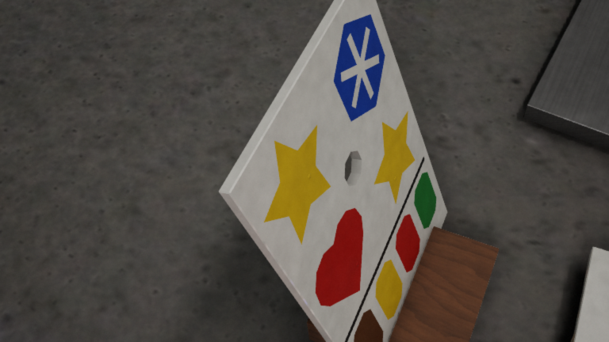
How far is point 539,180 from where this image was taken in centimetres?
25.2

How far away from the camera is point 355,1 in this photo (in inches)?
6.46

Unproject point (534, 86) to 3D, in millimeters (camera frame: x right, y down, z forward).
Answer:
(95, -35, 277)

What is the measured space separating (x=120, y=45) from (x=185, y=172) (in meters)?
0.081

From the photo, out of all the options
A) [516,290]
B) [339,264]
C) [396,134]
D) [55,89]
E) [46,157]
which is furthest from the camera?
[55,89]

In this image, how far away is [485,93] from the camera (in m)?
0.277

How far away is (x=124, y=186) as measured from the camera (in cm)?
26.2

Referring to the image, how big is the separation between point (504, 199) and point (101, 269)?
14.9 centimetres

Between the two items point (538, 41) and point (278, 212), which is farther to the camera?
point (538, 41)

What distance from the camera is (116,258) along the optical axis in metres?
0.244

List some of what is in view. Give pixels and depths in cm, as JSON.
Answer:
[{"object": "holder", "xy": [438, 309], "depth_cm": 20.9}]

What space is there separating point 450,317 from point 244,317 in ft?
0.225

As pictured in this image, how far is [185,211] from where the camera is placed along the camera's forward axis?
0.254 m

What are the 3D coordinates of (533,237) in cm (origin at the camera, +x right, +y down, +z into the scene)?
(8.1, 2.4, 23.8)

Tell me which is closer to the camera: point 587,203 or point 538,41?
point 587,203

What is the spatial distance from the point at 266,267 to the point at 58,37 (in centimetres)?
15.7

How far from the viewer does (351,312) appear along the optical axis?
18.2 centimetres

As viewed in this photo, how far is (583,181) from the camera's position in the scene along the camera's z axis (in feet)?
0.821
